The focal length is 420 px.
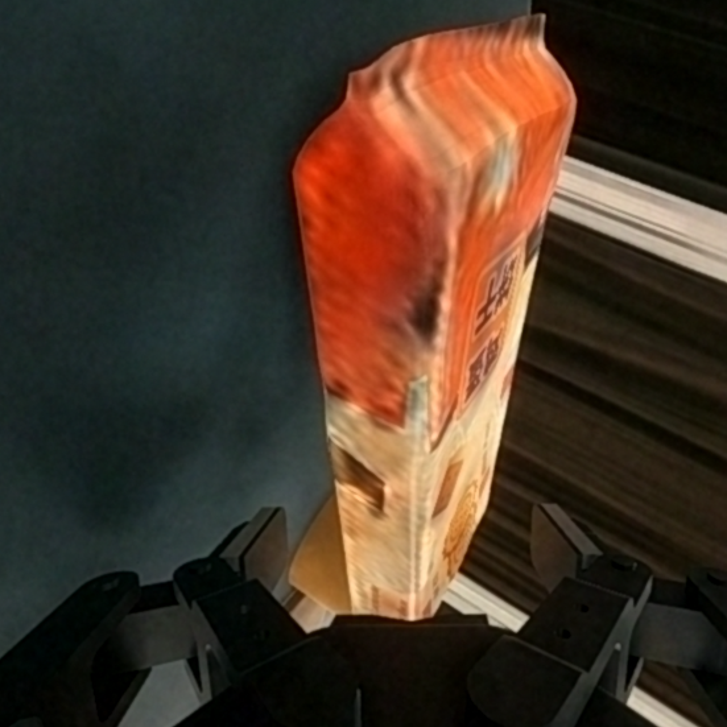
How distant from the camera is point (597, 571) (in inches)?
3.33

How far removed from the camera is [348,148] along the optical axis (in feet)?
0.273

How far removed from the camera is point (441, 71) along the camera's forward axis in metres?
0.101

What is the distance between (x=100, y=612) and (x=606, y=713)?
9.4 cm

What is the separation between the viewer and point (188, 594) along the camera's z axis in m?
0.088

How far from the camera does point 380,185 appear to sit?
0.083 m

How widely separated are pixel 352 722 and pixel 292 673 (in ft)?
0.035

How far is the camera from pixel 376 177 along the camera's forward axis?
83 millimetres

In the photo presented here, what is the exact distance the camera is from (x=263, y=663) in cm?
5.7

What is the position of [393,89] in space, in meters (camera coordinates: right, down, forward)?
(0.008, -0.052, 0.091)

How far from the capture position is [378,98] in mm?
88

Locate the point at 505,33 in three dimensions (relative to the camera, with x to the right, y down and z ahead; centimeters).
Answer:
(4.1, -8.5, 12.3)

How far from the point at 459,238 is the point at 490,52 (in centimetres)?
6.2

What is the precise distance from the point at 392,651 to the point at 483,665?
2.1 cm

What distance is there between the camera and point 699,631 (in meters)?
0.075

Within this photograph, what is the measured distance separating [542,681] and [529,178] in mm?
115

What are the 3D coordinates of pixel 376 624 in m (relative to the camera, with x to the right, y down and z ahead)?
(0.004, 0.052, 0.075)

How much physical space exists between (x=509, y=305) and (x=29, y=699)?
153mm
